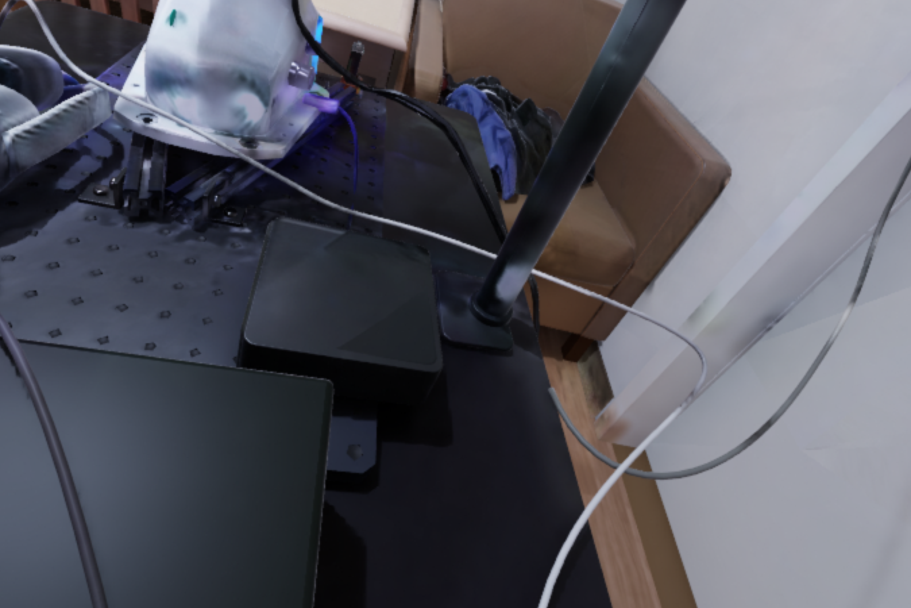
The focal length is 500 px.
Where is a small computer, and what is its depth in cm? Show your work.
Position in the image: (316, 314)
Edges: (250, 293), (438, 332)
Span in the image = √((438 − 250)² + (332 − 293)²) = 192 px
Actual span ≈ 11.8 cm
Distance from the camera = focal length × actual span / span in the image = 500 × 11.8 / 192 = 30.7 cm
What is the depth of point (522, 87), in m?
1.513
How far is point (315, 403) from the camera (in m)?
0.211
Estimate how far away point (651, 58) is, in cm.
28.1
